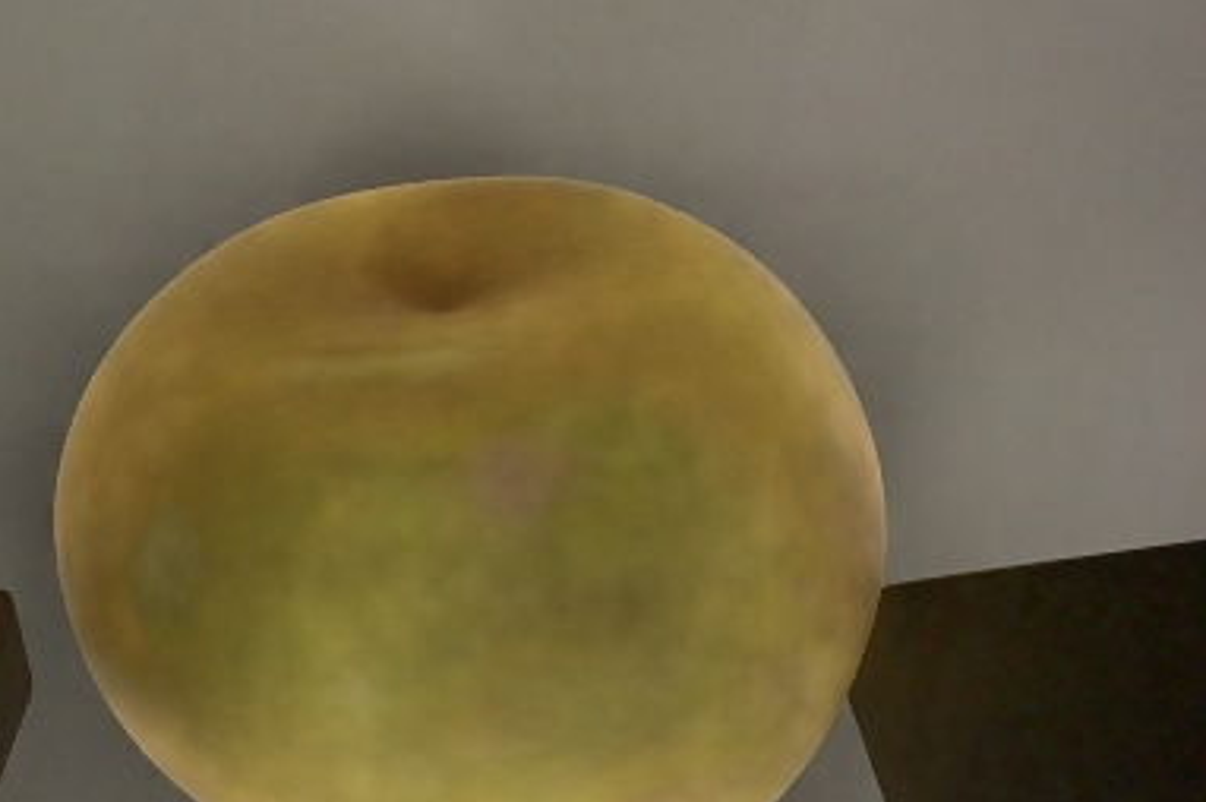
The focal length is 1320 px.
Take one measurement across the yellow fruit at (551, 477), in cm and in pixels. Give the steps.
Real size ~ 6.2 cm
Edges: (182, 789), (782, 284)
Size in pixels = sqrt((782 - 182)**2 + (789 - 284)**2) = 784 px
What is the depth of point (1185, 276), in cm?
15.4
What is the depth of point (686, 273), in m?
0.10
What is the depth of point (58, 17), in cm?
15.0
